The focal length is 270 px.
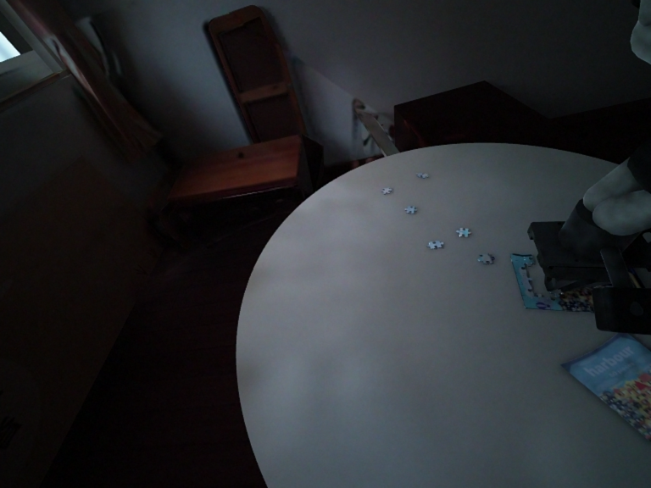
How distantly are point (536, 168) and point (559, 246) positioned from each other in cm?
33.8

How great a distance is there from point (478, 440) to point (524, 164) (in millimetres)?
537

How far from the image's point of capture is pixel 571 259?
302 millimetres

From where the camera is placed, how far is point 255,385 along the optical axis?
0.40 meters

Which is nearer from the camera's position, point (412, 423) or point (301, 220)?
point (412, 423)

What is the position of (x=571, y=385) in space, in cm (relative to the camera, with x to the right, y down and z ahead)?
(28.8, 16.5, 31.7)

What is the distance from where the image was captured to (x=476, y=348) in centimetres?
36.5

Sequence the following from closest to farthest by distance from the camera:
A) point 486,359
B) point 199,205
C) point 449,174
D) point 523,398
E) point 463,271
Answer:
point 523,398 → point 486,359 → point 463,271 → point 449,174 → point 199,205

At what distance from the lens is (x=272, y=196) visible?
4.460ft

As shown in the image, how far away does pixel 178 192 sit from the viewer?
1.44 m

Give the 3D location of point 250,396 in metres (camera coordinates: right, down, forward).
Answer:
(-0.108, 0.218, 0.388)

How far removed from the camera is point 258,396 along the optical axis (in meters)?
0.39

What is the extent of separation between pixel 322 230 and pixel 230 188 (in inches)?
36.63

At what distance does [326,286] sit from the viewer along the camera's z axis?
483 millimetres

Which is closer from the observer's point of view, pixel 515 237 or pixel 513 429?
pixel 513 429

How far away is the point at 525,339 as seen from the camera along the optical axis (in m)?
0.36

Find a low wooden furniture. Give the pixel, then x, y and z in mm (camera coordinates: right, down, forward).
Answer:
[272, 170], at (-268, -372, 1373)
